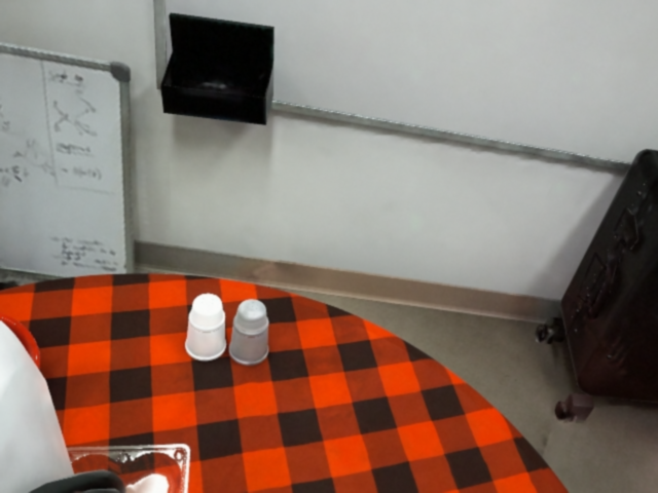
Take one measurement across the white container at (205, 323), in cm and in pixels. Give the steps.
Real span: about 3.7 cm
Edges: (188, 327), (225, 327)
Span in pixels = 225 - 188 = 37 px
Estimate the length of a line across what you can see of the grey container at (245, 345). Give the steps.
Real span: about 3.7 cm
Edges: (232, 332), (268, 332)
Span in pixels = 268 - 232 = 36 px
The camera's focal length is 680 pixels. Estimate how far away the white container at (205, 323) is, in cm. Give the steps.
Depth = focal length * real span / span in pixels = 680 * 3.7 / 37 = 68.0 cm
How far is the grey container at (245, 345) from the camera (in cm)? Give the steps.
Depth = focal length * real span / span in pixels = 680 * 3.7 / 36 = 69.9 cm
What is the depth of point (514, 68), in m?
1.40
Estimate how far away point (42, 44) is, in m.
1.38
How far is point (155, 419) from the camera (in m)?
0.67
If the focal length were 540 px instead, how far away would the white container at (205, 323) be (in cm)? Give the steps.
Depth = focal length * real span / span in pixels = 540 * 3.7 / 37 = 54.0 cm
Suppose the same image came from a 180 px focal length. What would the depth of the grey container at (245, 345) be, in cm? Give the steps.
Depth = focal length * real span / span in pixels = 180 * 3.7 / 36 = 18.5 cm
